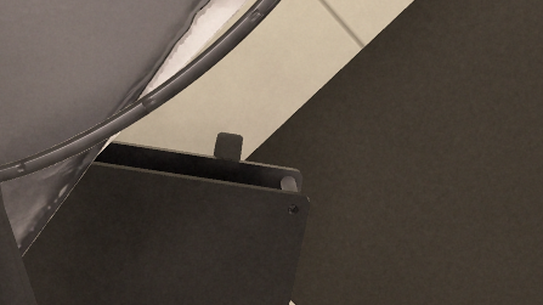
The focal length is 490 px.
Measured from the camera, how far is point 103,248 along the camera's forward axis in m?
0.586

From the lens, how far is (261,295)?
2.006 ft

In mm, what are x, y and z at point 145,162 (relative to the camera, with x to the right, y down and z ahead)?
(-169, 13, 651)

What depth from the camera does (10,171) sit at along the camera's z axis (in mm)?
147

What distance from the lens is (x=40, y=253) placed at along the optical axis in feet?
1.919

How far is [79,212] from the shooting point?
571mm

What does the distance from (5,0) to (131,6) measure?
0.039 m

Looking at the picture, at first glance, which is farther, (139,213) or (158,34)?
(139,213)

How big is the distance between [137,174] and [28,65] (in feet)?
1.357

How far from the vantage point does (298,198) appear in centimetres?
57.6

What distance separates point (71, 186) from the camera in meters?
0.170

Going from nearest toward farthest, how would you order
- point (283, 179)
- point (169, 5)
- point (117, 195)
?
point (169, 5) → point (117, 195) → point (283, 179)

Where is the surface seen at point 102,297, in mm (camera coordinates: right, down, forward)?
(-209, 179, 605)

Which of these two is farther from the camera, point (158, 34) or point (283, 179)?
point (283, 179)

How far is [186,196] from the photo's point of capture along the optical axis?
57.0 cm

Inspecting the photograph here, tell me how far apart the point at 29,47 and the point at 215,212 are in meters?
0.434

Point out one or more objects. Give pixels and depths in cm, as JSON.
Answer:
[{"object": "black handpiece cable", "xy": [208, 60], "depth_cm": 14.2}]
